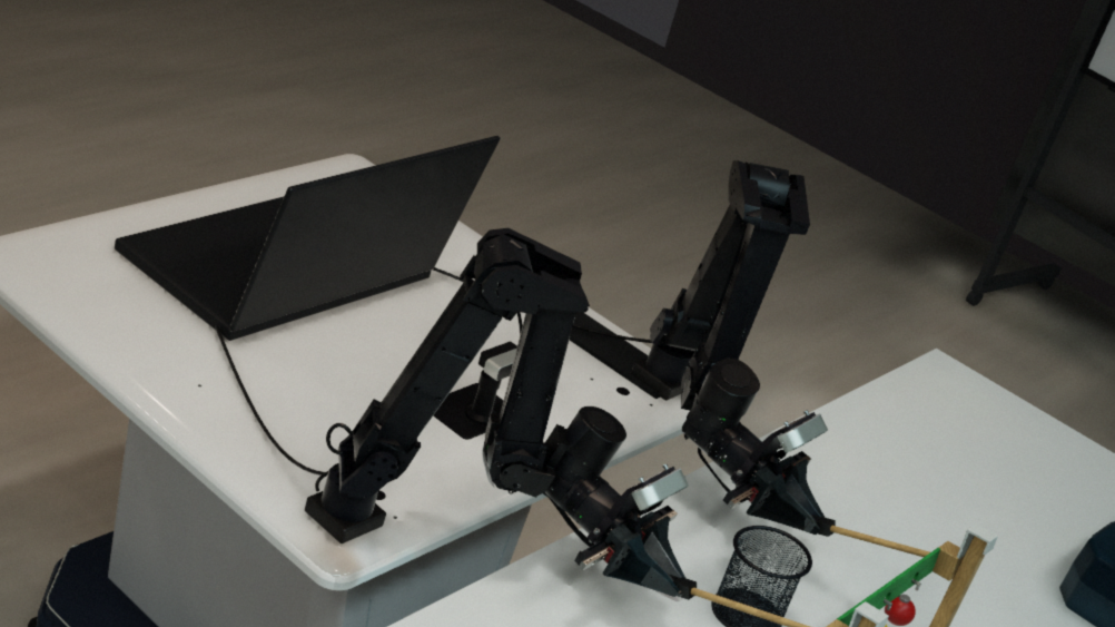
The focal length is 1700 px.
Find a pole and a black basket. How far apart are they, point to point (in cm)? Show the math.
Pole: at (689, 588), depth ~ 186.0 cm
Black basket: at (761, 603), depth ~ 200.2 cm
Difference across the image ~ 11.4 cm
Depth difference = 200.2 - 186.0 = 14.2 cm
Distance = sqrt(difference across the image**2 + depth difference**2) = sqrt(11.4**2 + 14.2**2) = 18.2 cm
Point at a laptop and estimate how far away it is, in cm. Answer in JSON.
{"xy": [382, 244], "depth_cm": 230.7}
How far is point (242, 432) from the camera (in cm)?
207.2
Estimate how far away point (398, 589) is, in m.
2.282
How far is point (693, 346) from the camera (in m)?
2.275
